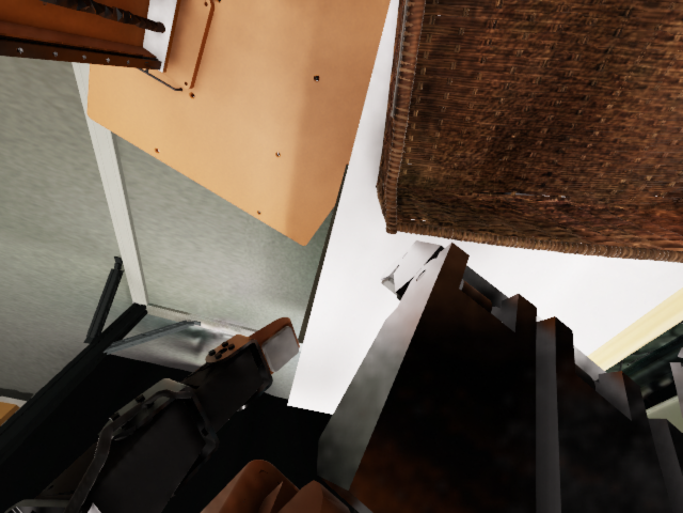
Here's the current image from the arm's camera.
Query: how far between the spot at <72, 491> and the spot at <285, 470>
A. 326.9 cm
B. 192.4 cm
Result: B
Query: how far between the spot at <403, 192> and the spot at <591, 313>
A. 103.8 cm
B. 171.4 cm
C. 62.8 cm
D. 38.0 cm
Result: D
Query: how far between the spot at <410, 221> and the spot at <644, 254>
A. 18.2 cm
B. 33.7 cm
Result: A
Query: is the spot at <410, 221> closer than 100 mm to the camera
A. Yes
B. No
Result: B
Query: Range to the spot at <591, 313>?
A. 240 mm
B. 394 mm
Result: B
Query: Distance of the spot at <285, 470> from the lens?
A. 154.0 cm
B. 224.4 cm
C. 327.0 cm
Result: A
